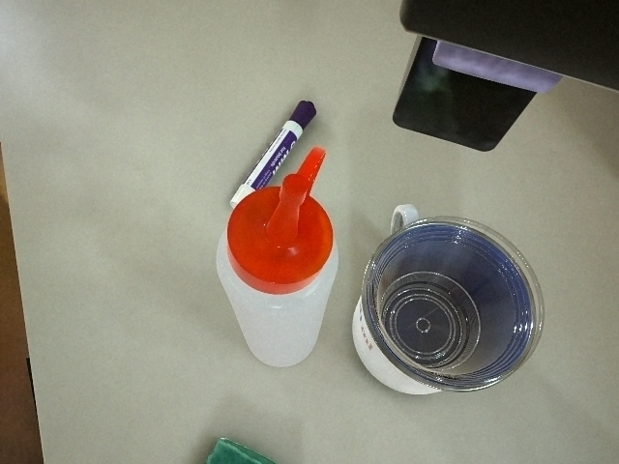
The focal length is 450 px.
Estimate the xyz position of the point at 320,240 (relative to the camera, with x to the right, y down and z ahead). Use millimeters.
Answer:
(4, 3, 173)

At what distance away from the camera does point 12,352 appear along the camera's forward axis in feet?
3.438

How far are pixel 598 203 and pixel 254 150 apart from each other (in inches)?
11.84

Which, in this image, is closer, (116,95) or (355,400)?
(355,400)

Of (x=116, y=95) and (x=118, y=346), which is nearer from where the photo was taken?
(x=118, y=346)

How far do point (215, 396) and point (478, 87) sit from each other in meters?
0.285

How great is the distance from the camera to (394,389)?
1.011ft

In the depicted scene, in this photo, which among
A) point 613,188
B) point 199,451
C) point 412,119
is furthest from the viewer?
point 613,188

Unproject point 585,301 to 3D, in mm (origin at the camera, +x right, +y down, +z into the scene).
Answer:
(215, 54, 350)

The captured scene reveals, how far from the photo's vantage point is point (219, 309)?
1.097ft

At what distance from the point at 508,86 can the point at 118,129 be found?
1.266 ft

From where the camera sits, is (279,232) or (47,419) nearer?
(279,232)

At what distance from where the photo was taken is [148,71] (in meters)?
0.427

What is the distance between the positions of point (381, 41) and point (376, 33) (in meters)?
0.011

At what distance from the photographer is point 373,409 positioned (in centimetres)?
31.0

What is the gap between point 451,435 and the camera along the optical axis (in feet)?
1.002

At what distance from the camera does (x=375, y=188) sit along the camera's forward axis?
0.384m

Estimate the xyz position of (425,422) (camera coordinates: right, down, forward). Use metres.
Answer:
(0.079, 0.131, 0.308)

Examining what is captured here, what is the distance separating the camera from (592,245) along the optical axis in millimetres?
370

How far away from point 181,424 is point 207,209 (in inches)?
6.40

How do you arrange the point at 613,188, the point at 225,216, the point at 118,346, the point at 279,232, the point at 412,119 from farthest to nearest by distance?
the point at 613,188 > the point at 225,216 > the point at 118,346 > the point at 279,232 > the point at 412,119

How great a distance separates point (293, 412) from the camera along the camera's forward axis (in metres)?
0.307
